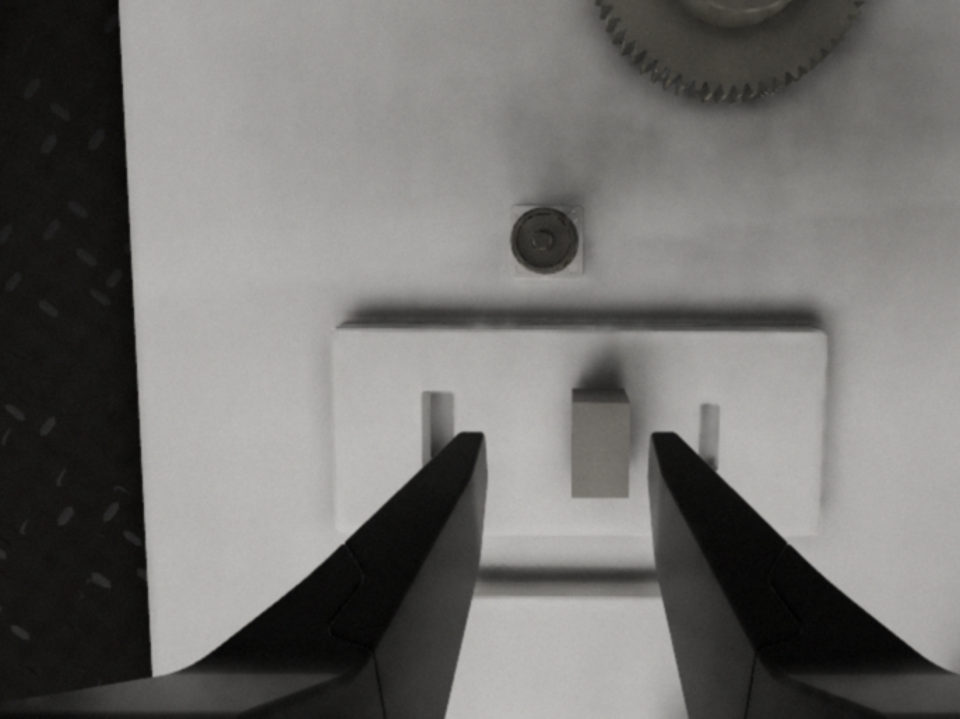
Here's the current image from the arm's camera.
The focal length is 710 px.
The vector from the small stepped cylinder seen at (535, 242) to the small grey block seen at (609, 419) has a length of four centimetres.
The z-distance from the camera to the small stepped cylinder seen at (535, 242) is fourteen centimetres.
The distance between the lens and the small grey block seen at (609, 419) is fifteen centimetres.
